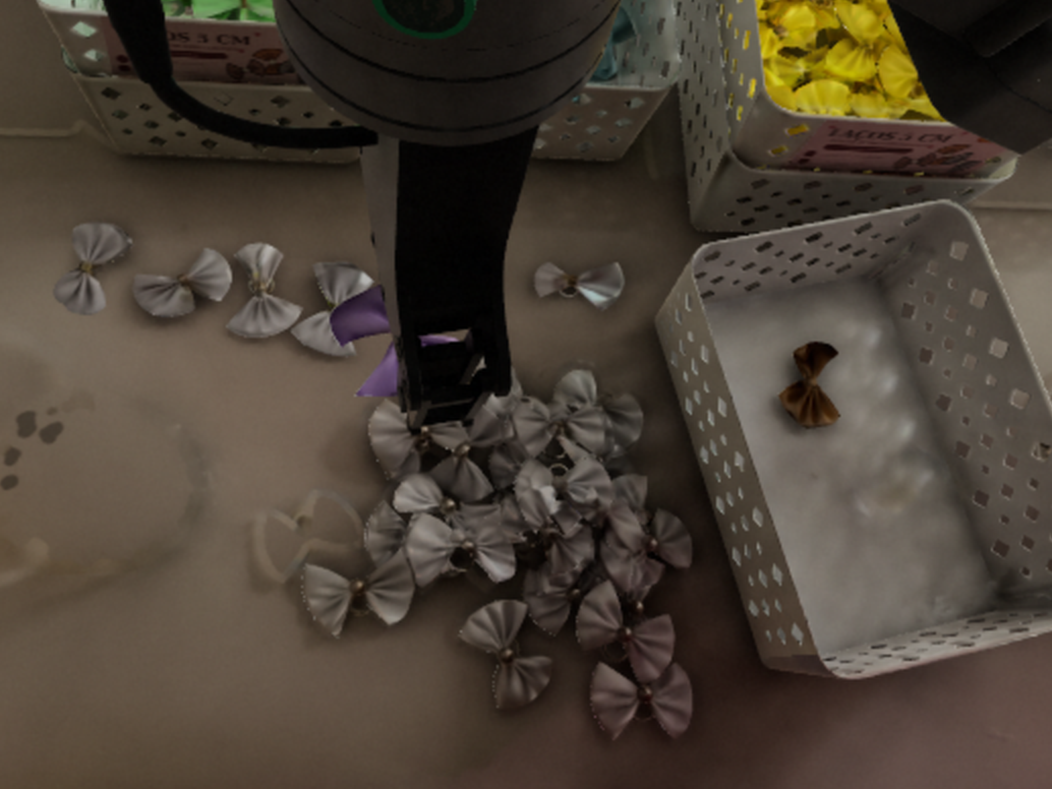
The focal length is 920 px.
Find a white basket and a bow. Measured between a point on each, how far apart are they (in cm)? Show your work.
White basket: at (898, 497), depth ≈ 42.6 cm
Bow: at (422, 531), depth ≈ 39.0 cm
Difference across the image ≈ 22.1 cm
Depth difference = 42.6 - 39.0 = 3.6 cm
Total distance = √(difference across the image² + depth difference²) = √(22.1² + 3.6²) = 22.4 cm
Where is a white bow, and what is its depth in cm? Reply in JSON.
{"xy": [265, 261], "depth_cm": 43.0}
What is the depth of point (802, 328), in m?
0.445
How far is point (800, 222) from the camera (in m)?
0.461
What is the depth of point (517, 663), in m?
0.391
